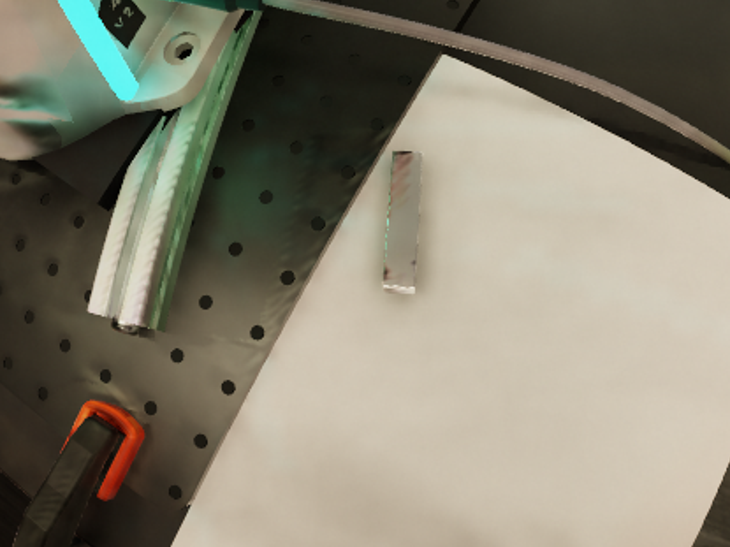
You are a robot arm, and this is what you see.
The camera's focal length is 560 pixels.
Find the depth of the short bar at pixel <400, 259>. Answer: 216 millimeters
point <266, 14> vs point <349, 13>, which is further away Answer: point <266, 14>
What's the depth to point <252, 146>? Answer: 237 millimeters
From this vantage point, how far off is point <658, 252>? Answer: 220 millimeters
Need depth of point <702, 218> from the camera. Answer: 221 millimeters
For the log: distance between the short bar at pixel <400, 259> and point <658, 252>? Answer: 114 millimeters
